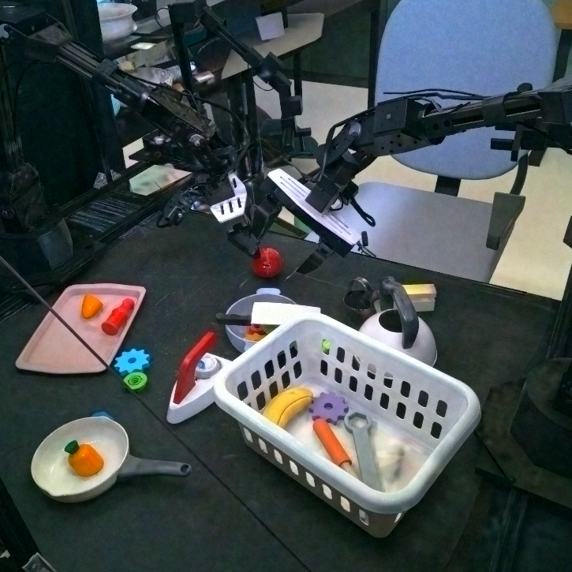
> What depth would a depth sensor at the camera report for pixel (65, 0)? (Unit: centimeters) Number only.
114.8
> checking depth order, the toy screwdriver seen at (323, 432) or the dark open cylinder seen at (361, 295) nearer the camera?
toy screwdriver
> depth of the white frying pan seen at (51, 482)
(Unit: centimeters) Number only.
72.3
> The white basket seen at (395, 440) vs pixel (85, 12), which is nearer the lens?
white basket seen at (395, 440)
